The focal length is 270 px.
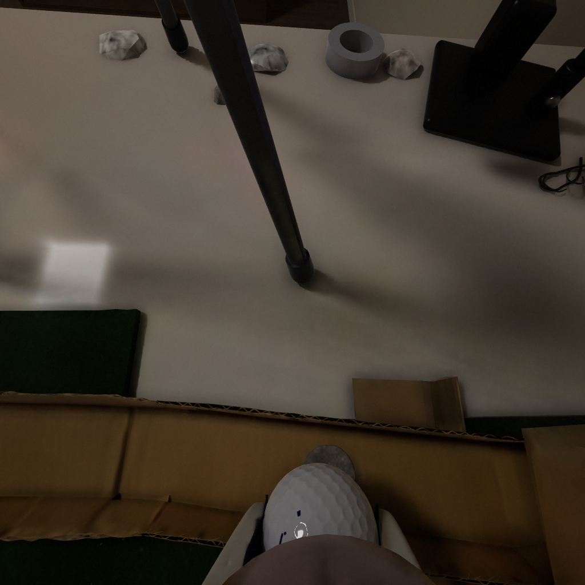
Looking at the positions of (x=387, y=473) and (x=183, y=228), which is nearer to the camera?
(x=387, y=473)

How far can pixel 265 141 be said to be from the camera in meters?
0.109

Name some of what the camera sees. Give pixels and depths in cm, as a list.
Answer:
- black stand (513, 117): 27.3 cm
- black tripod (218, 31): 7.7 cm

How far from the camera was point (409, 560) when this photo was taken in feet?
0.287

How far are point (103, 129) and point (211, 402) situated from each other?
0.864 ft

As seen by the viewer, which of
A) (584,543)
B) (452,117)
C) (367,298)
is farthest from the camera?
(452,117)

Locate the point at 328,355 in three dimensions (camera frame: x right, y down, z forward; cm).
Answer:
(2.7, 4.7, 20.2)

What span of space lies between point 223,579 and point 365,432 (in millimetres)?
95

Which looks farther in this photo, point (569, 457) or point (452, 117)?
point (452, 117)

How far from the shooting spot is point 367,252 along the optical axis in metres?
0.230

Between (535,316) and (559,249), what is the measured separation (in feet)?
0.241

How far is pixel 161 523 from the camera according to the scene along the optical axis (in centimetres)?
13.8

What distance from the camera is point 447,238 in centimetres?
23.9

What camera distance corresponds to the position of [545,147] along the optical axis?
264 millimetres

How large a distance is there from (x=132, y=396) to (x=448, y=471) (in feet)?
0.646

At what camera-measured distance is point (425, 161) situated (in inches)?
10.41

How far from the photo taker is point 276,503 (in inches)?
3.87

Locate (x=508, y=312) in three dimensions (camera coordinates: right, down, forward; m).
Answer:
(0.176, 0.017, 0.222)
